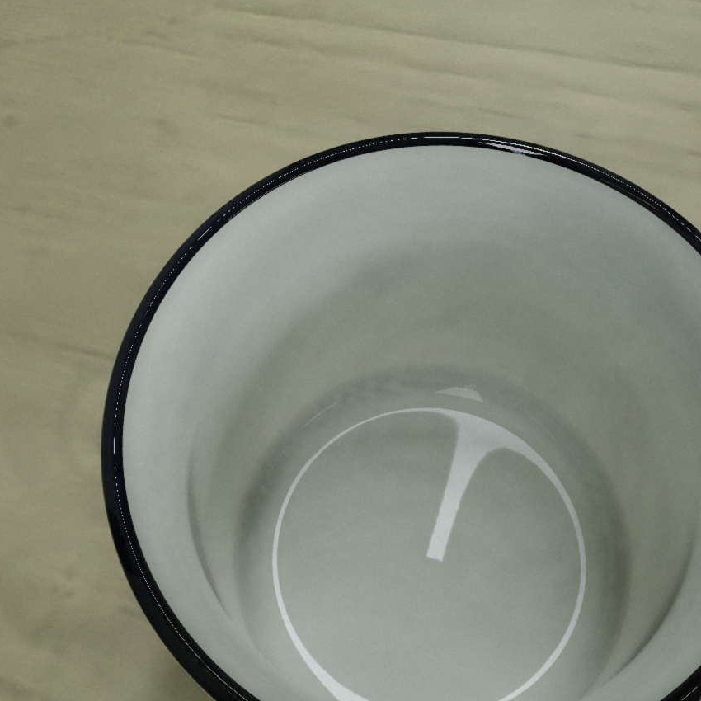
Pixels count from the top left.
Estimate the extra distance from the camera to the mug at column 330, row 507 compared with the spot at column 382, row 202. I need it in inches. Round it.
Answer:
around 2 inches
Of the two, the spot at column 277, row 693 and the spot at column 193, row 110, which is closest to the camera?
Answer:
the spot at column 277, row 693
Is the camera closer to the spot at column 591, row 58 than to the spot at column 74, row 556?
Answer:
nope
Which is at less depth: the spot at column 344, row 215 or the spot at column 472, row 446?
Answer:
the spot at column 344, row 215
